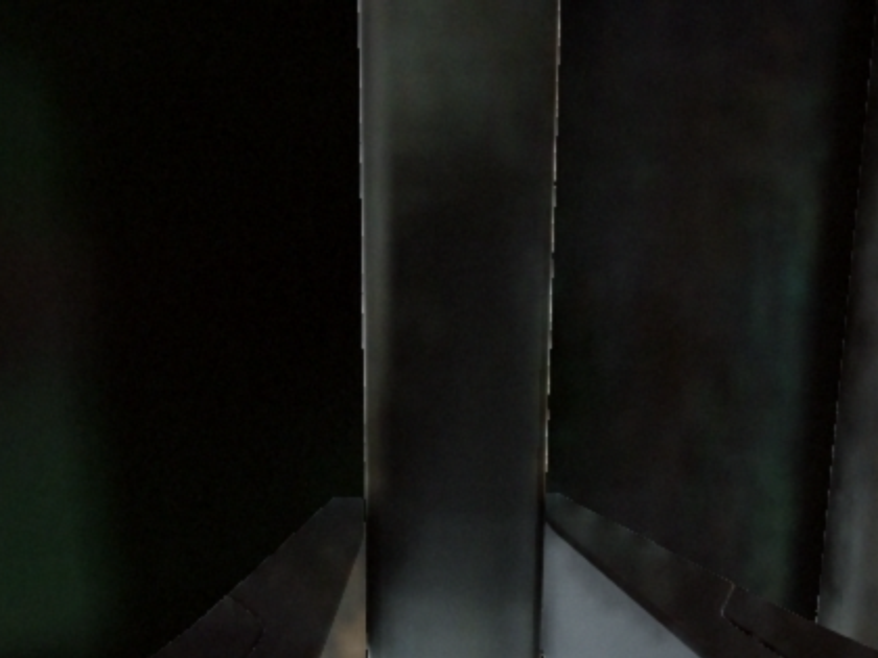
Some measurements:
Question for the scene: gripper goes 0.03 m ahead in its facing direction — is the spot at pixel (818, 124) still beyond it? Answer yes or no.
Yes.

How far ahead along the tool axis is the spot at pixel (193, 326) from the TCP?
0.111 m.

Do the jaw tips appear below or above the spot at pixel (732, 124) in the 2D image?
Below.

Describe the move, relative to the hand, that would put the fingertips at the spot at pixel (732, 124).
0.054 m right; 0.052 m up; 0.045 m forward.

